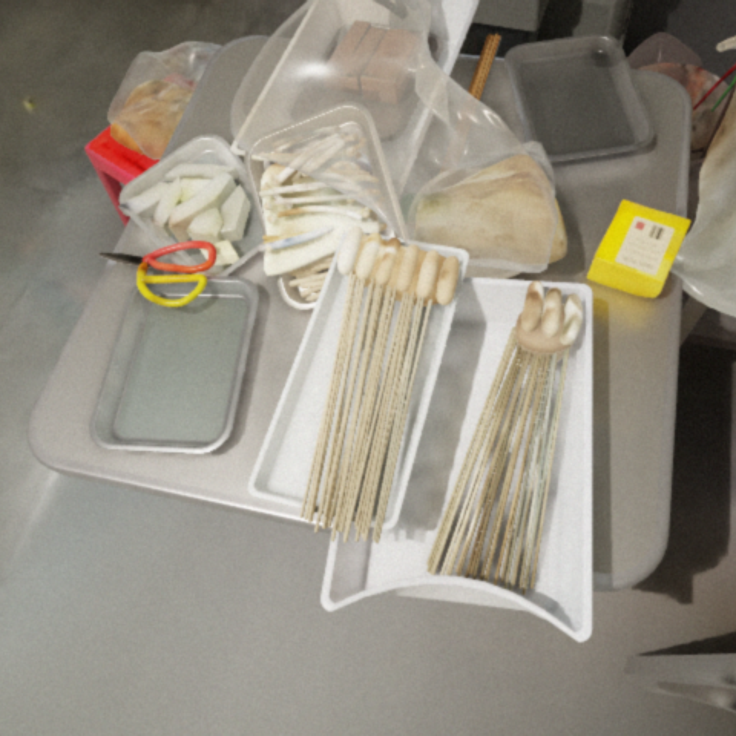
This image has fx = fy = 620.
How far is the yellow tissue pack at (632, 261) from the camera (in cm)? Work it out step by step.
True span ≈ 11.1 cm
Opposite edges: (620, 289), (655, 210)
Span in pixels = √((655 - 620)² + (289 - 210)²) = 86 px
Depth = focal length × true span / span in pixels = 620 × 11.1 / 86 = 80.0 cm
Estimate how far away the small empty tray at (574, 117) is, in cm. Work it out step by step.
True span ≈ 18.7 cm
Opposite edges: (518, 113), (636, 81)
Span in pixels = √((636 - 518)² + (113 - 81)²) = 122 px
Depth = focal length × true span / span in pixels = 620 × 18.7 / 122 = 95.0 cm
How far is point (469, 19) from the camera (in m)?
0.949
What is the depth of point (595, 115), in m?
0.939
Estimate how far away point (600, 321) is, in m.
0.792
